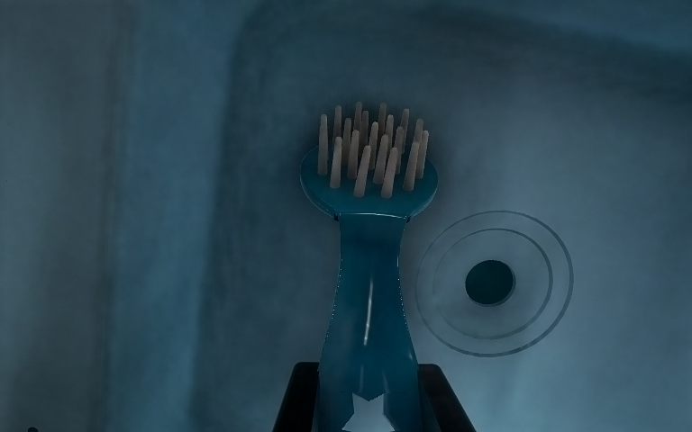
depth to the blue utensil seen at (351, 188): 9 cm
pixel (315, 355) depth: 14 cm
proximity winner pixel (404, 336) vs pixel (571, 336): pixel (404, 336)
pixel (188, 358) distance from viewpoint: 12 cm
proximity winner pixel (621, 243) vs pixel (168, 23): pixel (168, 23)
pixel (310, 354) z distance from camera: 14 cm
3D distance between pixel (315, 355) and the blue utensil seen at (351, 188): 8 cm
